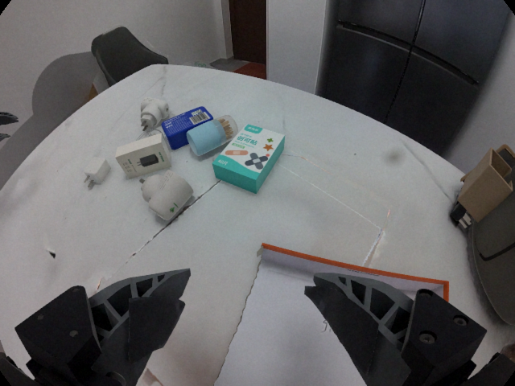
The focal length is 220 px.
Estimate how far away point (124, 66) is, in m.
1.08
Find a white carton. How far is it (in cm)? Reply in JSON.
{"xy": [145, 154], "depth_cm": 28.7}
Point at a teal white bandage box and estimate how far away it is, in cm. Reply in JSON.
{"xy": [254, 160], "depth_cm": 28.4}
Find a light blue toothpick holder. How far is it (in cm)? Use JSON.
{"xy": [207, 138], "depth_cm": 30.8}
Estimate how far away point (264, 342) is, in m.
0.18
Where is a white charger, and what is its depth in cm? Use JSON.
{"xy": [94, 170], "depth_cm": 29.2}
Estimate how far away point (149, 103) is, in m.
0.37
